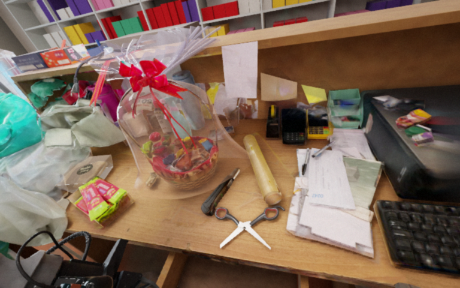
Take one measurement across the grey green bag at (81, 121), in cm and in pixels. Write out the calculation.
True size ~ 17.2 cm
Opposite edges: (81, 145), (82, 98)
Size in the image = sqrt((82 - 81)**2 + (145 - 98)**2) = 47 px
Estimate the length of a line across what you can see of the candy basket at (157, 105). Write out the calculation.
True size ~ 43.4 cm
Opposite edges: (144, 34), (181, 198)
Size in the image = sqrt((181 - 144)**2 + (198 - 34)**2) = 168 px
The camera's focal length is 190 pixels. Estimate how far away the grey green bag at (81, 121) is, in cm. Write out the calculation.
Depth = focal length * true size / size in the image = 190 * 17.2 / 47 = 69.5 cm
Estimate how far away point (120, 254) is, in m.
0.307
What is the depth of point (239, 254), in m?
0.398
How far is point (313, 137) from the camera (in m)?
0.624
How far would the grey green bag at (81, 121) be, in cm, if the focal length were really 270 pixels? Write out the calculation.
Depth = focal length * true size / size in the image = 270 * 17.2 / 47 = 98.8 cm
